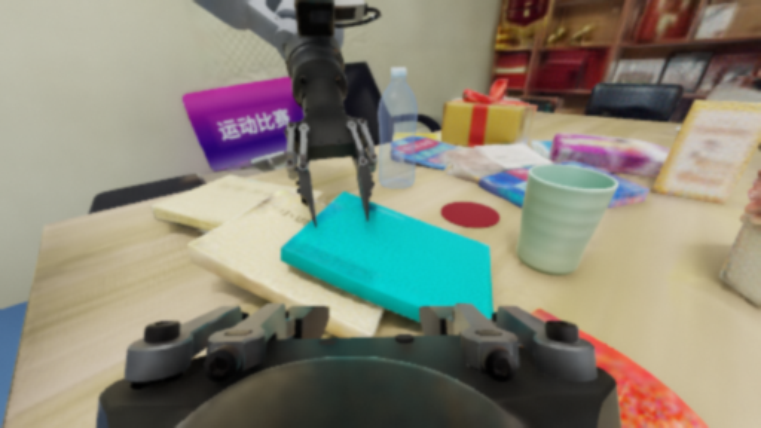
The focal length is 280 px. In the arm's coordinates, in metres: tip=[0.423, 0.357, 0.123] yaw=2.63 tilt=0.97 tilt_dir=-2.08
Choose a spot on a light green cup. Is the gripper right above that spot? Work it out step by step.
Light green cup: at (546, 232)
Where the gripper would land: (376, 398)
Error right in the image: about 0.178 m
Error up in the image: about 0.136 m
Image right, in the arm's axes = (cos(yaw), sin(yaw)) = (cos(2.63), sin(2.63)) = (-0.872, 0.490)
Image up, in the arm's axes = (-sin(yaw), cos(yaw)) = (-0.490, -0.872)
Move = error right * image right + error up * image up = 0.178 * (-0.872, 0.490) + 0.136 * (-0.490, -0.872) = (-0.222, -0.031) m
Goal = tip + move = (0.423, 0.357) + (-0.222, -0.031) = (0.201, 0.326) m
Length of the move = sqrt((-0.222)^2 + (-0.031)^2) = 0.224 m
Lined up (within 0.02 m)? 0.224 >= 0.02, so no
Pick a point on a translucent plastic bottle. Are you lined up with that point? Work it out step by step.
Translucent plastic bottle: at (402, 128)
Where the gripper would land: (376, 398)
Error right in the image: about 0.043 m
Error up in the image: about 0.397 m
Image right, in the arm's axes = (cos(yaw), sin(yaw)) = (cos(2.63), sin(2.63)) = (-0.872, 0.490)
Image up, in the arm's axes = (-sin(yaw), cos(yaw)) = (-0.490, -0.872)
Move = error right * image right + error up * image up = 0.043 * (-0.872, 0.490) + 0.397 * (-0.490, -0.872) = (-0.232, -0.325) m
Goal = tip + move = (0.423, 0.357) + (-0.232, -0.325) = (0.191, 0.032) m
Length of the move = sqrt((-0.232)^2 + (-0.325)^2) = 0.399 m
Lined up (within 0.02 m)? 0.399 >= 0.02, so no
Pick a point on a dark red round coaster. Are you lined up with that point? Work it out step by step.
Dark red round coaster: at (467, 213)
Where the gripper would land: (376, 398)
Error right in the image: about 0.144 m
Error up in the image: about 0.287 m
Image right, in the arm's axes = (cos(yaw), sin(yaw)) = (cos(2.63), sin(2.63)) = (-0.872, 0.490)
Image up, in the arm's axes = (-sin(yaw), cos(yaw)) = (-0.490, -0.872)
Move = error right * image right + error up * image up = 0.144 * (-0.872, 0.490) + 0.287 * (-0.490, -0.872) = (-0.266, -0.180) m
Goal = tip + move = (0.423, 0.357) + (-0.266, -0.180) = (0.157, 0.177) m
Length of the move = sqrt((-0.266)^2 + (-0.180)^2) = 0.321 m
Lined up (within 0.02 m)? 0.321 >= 0.02, so no
